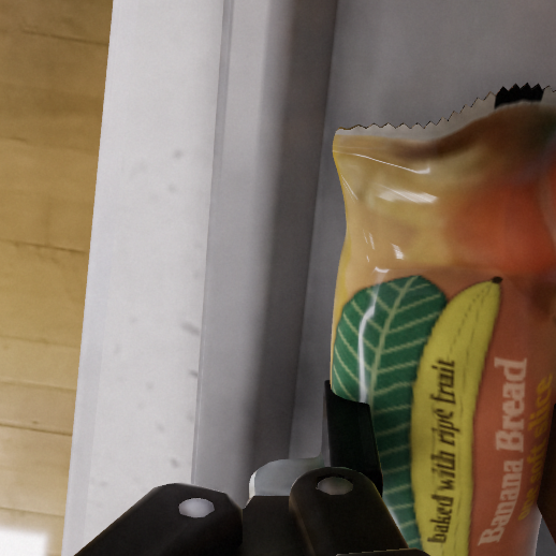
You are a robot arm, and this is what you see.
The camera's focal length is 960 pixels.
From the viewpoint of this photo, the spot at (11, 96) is 1037 millimeters away.
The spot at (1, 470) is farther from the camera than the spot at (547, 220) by 1025 millimeters.
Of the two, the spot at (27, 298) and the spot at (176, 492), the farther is the spot at (27, 298).
